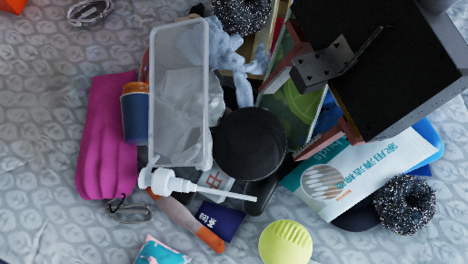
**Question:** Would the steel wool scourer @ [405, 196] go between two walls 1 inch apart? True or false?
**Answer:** False

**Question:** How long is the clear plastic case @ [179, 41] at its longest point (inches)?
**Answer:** 6.0 inches

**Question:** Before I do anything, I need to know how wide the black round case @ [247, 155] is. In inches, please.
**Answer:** 2.9 inches

